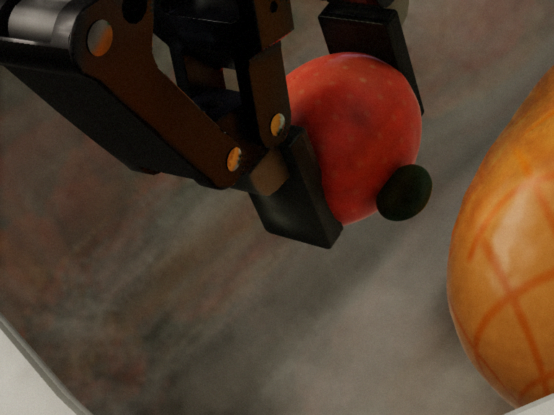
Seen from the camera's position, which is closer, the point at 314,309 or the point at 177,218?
the point at 314,309

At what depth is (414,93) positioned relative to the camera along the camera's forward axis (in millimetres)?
287

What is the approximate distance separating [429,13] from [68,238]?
155 mm

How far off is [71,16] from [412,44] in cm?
21.9

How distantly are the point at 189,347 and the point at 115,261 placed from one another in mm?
39

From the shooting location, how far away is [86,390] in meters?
0.335

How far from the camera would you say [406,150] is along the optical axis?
267mm

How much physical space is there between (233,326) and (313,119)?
4.29 inches

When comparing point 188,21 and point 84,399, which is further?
point 84,399

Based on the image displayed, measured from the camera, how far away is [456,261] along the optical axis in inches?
8.35

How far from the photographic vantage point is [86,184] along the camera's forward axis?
344mm

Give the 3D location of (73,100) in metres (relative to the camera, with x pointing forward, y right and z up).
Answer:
(0.206, -0.040, 0.021)

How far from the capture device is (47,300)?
34.4cm

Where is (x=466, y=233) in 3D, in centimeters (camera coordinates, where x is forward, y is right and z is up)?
(21.1, 3.8, -0.5)

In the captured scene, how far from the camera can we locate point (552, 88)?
8.60 inches

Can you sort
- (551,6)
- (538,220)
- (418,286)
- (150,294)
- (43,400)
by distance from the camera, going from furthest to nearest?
1. (551,6)
2. (150,294)
3. (418,286)
4. (538,220)
5. (43,400)

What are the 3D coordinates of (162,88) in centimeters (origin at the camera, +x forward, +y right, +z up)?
(20.4, -2.2, 2.3)

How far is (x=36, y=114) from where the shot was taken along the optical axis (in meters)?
0.326

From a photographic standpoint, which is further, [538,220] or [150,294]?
[150,294]

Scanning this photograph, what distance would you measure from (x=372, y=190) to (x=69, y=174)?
0.119 metres

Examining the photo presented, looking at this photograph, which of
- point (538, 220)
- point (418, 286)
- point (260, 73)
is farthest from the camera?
point (418, 286)

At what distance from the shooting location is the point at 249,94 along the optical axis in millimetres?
231

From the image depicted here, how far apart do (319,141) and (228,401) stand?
0.334 ft
